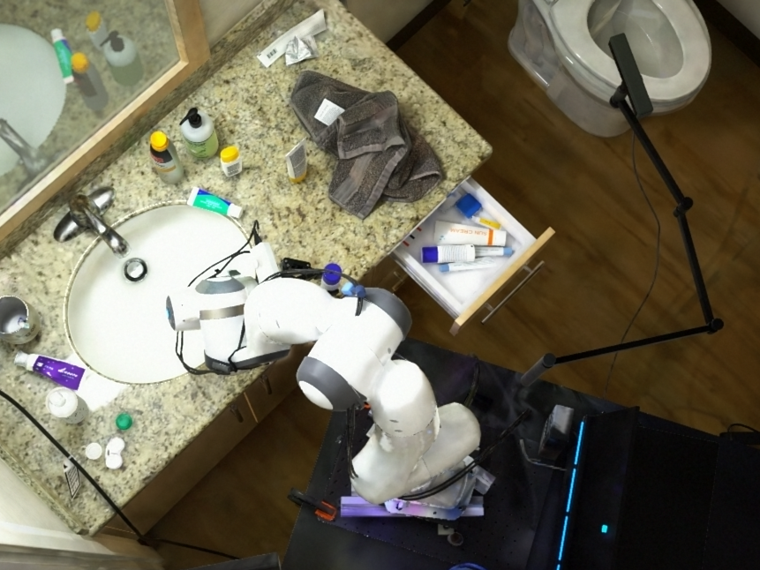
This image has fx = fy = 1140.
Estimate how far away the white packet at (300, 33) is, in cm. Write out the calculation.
Real span ≈ 17.2 cm
Edges: (260, 60), (324, 18)
Apparent span = sqrt((324 - 260)^2 + (60 - 18)^2) = 77 px
Distance from the camera = focal length * real span / apparent span = 1140 * 17.2 / 77 = 254.6 cm
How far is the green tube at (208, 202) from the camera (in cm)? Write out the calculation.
Real span ≈ 9.9 cm
Edges: (190, 195), (231, 212)
Apparent span = sqrt((231 - 190)^2 + (212 - 195)^2) = 44 px
Distance from the camera = focal length * real span / apparent span = 1140 * 9.9 / 44 = 256.5 cm
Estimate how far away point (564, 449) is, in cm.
250.6
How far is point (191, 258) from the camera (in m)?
2.546
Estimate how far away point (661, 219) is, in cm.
339.6
